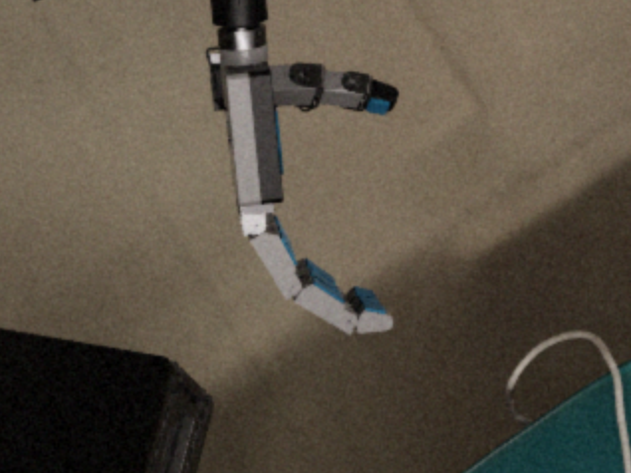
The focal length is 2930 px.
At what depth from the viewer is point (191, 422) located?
106.78 inches

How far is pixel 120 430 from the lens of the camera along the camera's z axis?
262.5 centimetres

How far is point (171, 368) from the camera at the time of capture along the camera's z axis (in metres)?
2.64

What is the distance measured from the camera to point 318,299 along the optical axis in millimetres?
2471

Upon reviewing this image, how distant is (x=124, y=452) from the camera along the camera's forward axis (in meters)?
2.62

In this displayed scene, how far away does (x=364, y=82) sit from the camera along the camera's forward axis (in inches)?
100.20

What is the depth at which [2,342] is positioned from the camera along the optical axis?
8.812 ft

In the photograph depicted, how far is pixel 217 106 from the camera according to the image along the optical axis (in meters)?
2.54

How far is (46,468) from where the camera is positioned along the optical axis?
2631 millimetres
